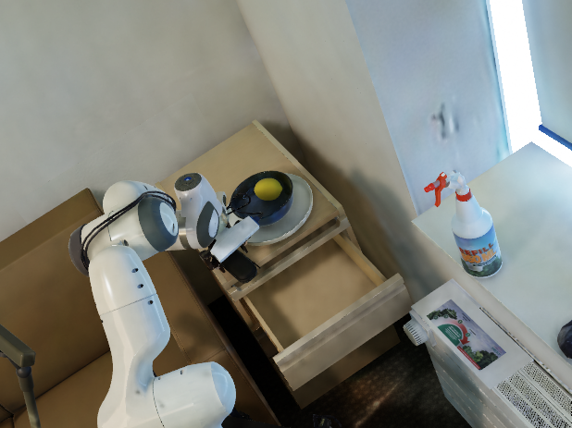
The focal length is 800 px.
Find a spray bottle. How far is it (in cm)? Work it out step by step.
Pixel: (466, 227)
Opposite edges: (455, 241), (494, 231)
Span in the image = √((494 - 455)² + (241 - 231)²) = 40 px
True span ≈ 8.5 cm
Depth = focal length × true span / span in the image = 800 × 8.5 / 40 = 170.0 cm
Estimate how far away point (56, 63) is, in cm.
226.7
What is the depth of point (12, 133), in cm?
231.9
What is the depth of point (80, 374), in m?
2.550
